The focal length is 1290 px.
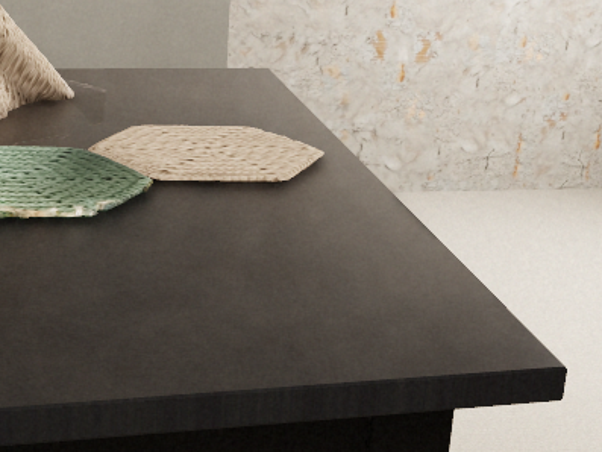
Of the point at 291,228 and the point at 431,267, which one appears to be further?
the point at 291,228

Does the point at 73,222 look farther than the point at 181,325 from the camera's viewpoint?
Yes

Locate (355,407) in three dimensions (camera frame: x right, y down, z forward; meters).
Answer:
(0.025, 0.082, 0.581)

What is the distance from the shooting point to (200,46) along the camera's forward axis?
1.952 m

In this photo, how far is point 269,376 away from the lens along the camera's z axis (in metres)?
0.576

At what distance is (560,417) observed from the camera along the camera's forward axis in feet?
7.447

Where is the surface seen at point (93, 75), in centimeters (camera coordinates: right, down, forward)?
(-18.9, -13.7, 117.9)

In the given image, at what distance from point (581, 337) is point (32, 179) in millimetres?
1973

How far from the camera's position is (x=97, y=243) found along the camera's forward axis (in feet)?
2.409

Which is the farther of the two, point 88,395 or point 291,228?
point 291,228

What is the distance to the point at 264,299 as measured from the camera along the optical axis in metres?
0.667

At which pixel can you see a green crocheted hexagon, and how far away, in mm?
[62,172], 849 mm

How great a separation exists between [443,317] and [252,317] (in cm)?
9.8

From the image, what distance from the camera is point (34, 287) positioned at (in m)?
0.662

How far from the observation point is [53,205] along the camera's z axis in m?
0.779

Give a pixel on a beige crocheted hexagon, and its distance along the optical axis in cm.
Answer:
[213, 155], 91.5 cm

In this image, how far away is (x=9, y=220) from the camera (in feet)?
2.504

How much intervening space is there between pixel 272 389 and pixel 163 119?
50.3 cm

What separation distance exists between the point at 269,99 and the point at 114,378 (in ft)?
1.946
